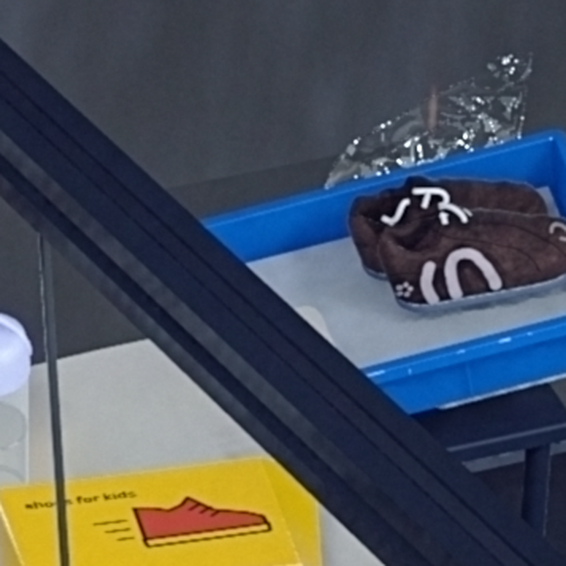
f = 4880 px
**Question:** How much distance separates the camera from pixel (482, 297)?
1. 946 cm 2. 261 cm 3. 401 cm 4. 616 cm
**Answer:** 3

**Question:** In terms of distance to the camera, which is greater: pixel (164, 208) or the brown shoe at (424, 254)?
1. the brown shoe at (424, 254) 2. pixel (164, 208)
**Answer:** 1

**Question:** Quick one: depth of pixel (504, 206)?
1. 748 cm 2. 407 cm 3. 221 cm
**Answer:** 2

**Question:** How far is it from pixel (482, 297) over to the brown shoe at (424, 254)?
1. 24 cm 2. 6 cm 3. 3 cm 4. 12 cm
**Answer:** 2

